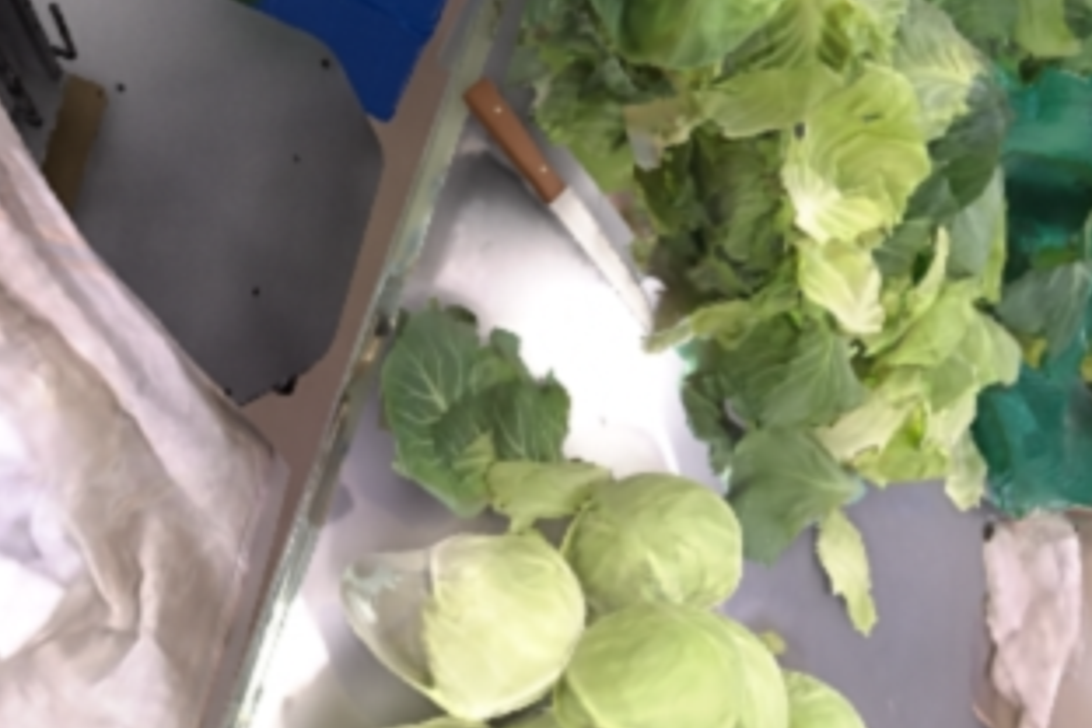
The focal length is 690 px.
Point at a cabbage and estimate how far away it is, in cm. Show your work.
Location: (484, 638)
Opposite edges: (371, 648), (584, 603)
Size in pixels = √((584 − 371)² + (648 − 603)²) = 218 px
True size ≈ 14.2 cm
Depth = focal length × true size / size in pixels = 690 × 14.2 / 218 = 44.9 cm
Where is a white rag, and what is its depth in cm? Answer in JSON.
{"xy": [1006, 673], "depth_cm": 72.6}
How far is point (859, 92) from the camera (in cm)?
50.2
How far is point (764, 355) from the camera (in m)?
0.585
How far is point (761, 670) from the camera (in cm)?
50.0
